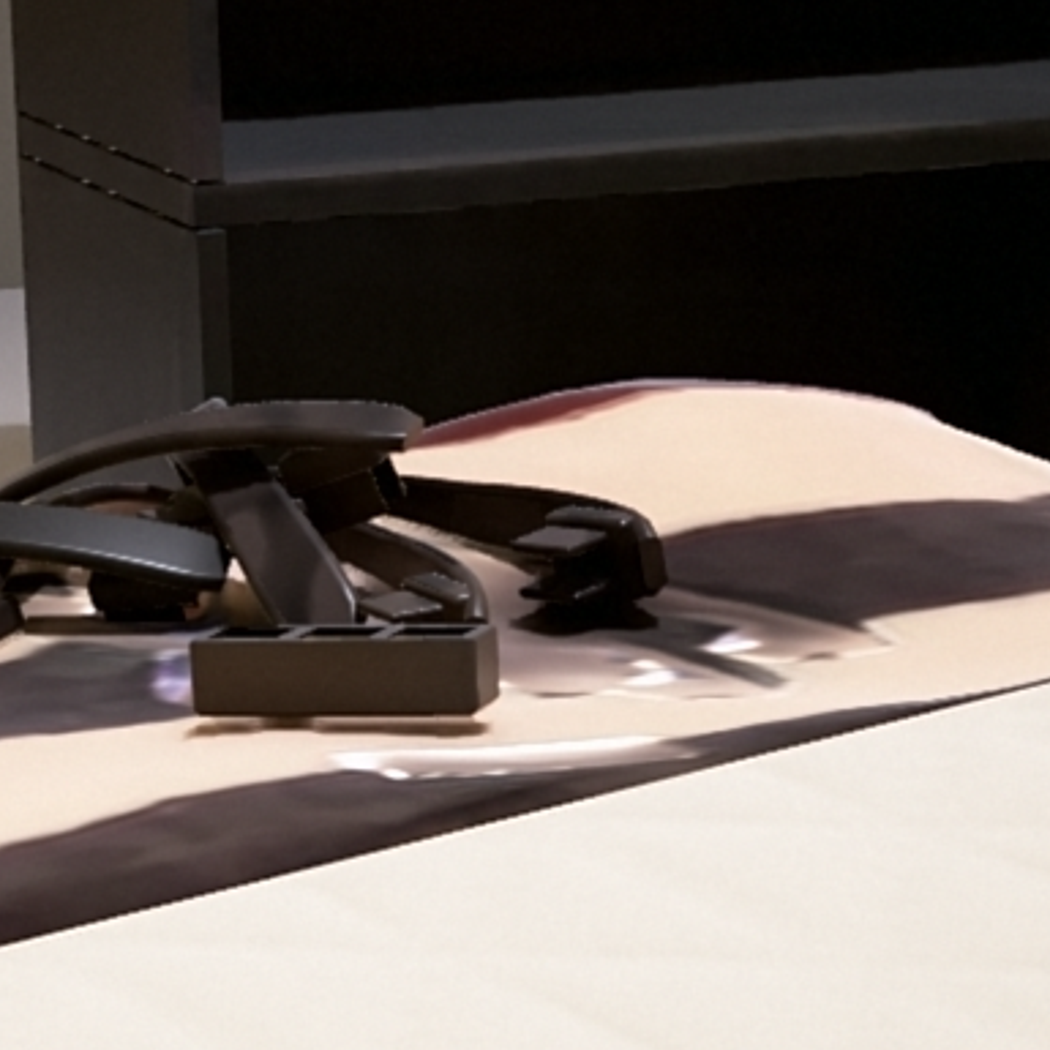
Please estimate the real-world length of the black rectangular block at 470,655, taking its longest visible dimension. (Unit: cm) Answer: ~4.5cm
